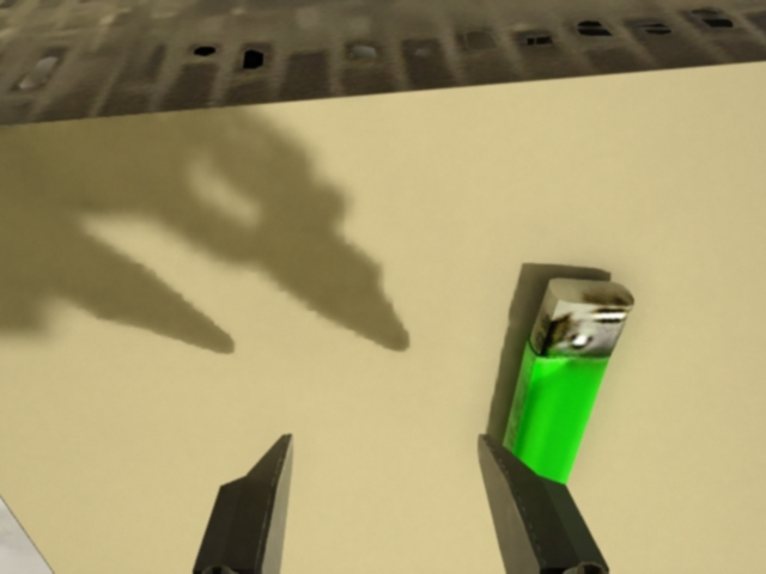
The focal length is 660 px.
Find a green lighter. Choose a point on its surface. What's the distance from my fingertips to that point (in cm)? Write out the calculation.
Where the fingertips would meet: at (385, 441), depth: about 17.9 cm
Green lighter: at (535, 434), depth: about 20.5 cm
Forward = object depth - fingertip depth = 20.5 - 17.9 = 2.6 cm
Right of the fingertips: about 4.8 cm
Down from the fingertips: about 0.4 cm
Distance = sqrt(forward^2 + right^2 + down^2) = sqrt(2.6^2 + 4.8^2 + 0.4^2) = 5.5 cm
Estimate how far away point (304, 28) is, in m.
0.180
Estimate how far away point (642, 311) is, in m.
0.191
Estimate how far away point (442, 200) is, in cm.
16.7
